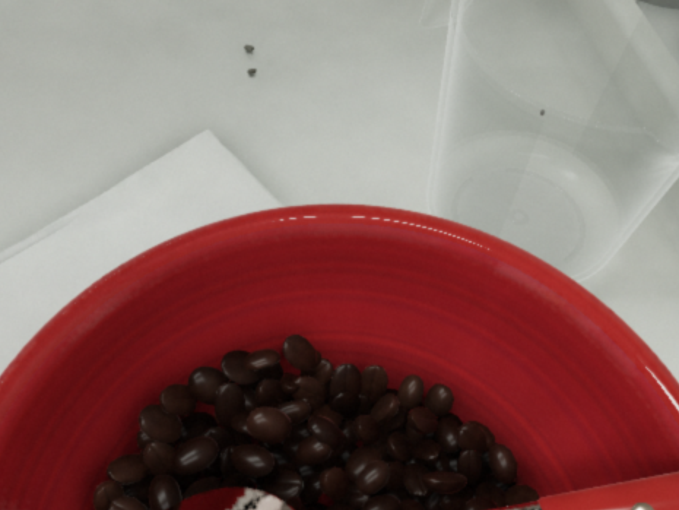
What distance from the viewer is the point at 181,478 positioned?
0.629ft

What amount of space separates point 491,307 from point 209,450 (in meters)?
0.081

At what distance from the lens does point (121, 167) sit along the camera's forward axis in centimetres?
27.4

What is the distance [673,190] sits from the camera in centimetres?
27.9

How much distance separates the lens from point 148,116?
290mm

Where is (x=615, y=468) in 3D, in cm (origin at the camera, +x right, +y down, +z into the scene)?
(6.6, 5.1, 17.6)

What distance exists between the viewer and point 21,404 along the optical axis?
15.7cm

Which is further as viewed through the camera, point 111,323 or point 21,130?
point 21,130

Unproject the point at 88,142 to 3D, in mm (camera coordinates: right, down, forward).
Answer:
(-95, -42, 280)

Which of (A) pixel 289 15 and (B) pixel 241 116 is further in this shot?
(A) pixel 289 15

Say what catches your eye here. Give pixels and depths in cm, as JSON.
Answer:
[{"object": "clear plastic container", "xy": [568, 38], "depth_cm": 25.0}]

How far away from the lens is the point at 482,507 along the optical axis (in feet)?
0.617

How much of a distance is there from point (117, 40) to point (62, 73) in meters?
0.029

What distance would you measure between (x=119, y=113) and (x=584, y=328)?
0.197 metres

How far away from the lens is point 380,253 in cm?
19.3

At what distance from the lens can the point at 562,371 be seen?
185mm

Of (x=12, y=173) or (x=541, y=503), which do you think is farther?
(x=12, y=173)
